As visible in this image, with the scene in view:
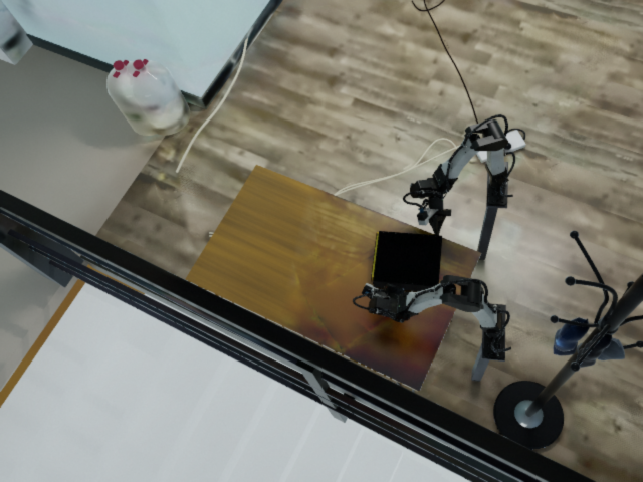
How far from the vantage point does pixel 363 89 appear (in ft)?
12.230

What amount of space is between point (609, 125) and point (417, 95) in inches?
41.81

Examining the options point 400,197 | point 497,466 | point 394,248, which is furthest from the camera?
point 400,197

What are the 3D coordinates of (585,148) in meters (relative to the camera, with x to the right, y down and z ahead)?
(1.422, -0.501, 3.363)

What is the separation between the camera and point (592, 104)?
3.470m

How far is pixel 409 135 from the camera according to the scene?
355.0 centimetres

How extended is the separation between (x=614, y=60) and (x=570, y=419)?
6.783 ft

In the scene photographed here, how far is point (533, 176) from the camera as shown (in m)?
3.334

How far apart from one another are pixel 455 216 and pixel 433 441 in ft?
4.520

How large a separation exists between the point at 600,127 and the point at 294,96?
1742 mm

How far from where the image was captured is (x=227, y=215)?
8.645 ft

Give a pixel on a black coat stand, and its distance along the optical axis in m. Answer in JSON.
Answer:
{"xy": [516, 404], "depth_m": 2.830}

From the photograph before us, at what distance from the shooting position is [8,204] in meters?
2.457

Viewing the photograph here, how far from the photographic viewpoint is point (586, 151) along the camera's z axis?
11.006 ft

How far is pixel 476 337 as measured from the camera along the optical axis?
301.2 centimetres

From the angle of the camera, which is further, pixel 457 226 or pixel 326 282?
pixel 457 226

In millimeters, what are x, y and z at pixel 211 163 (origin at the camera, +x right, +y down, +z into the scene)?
(-644, -456, 3653)

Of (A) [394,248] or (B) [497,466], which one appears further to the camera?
(A) [394,248]
